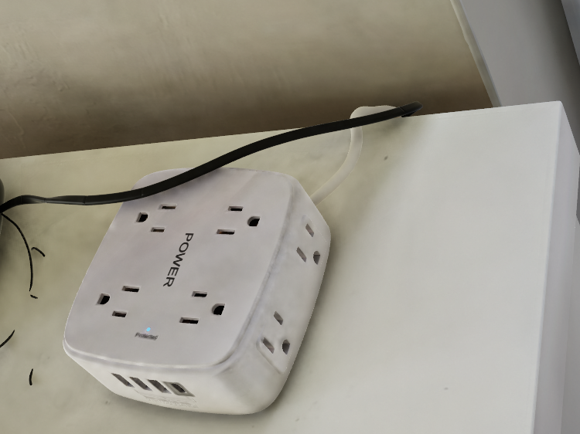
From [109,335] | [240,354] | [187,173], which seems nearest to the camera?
[240,354]

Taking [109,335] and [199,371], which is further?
[109,335]

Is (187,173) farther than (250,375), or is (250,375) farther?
(187,173)

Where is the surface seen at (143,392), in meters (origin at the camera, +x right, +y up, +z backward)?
(-0.064, -0.077, -0.428)

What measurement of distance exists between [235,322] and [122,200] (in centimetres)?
10.3

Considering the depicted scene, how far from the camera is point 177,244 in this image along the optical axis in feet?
1.429

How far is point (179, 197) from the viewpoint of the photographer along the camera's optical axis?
1.486 ft

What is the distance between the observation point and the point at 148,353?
1.330 feet

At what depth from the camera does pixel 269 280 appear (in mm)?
403

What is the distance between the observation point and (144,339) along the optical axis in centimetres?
41.1

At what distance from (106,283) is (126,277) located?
0.010m

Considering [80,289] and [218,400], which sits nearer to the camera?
[218,400]

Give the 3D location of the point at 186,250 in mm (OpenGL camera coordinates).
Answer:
(-46, -15, -431)

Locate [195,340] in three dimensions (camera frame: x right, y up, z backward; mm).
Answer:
(-39, -51, -398)

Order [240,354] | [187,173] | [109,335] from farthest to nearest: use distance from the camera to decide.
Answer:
[187,173]
[109,335]
[240,354]

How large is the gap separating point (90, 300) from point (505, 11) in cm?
29.2

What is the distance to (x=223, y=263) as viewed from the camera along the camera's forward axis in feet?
1.366

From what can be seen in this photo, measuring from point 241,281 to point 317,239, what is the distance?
1.83 inches

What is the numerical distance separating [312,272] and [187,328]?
6.2cm

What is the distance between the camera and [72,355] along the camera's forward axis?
0.427 m

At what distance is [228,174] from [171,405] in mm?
107

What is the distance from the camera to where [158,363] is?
0.400m

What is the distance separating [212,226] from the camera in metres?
0.433
